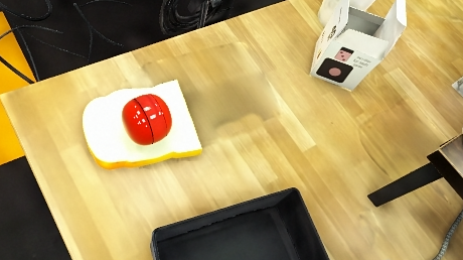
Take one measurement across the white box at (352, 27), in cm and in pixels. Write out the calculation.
Actual size ≈ 10.1 cm
Edges: (332, 14), (390, 51)
Size in pixels = sqrt((390 - 332)^2 + (51 - 14)^2) = 69 px
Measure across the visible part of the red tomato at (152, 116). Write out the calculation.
Actual size ≈ 5.4 cm
Edges: (143, 94), (161, 139)
Size in pixels = sqrt((161 - 143)^2 + (139 - 94)^2) = 48 px
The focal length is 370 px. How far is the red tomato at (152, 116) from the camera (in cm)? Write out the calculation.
Depth = focal length * actual size / size in pixels = 370 * 5.4 / 48 = 41.6 cm
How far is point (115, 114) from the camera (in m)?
0.455
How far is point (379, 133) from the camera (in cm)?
54.4
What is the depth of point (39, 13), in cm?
140.8
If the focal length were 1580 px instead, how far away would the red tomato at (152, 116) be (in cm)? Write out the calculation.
Depth = focal length * actual size / size in pixels = 1580 * 5.4 / 48 = 177.8 cm
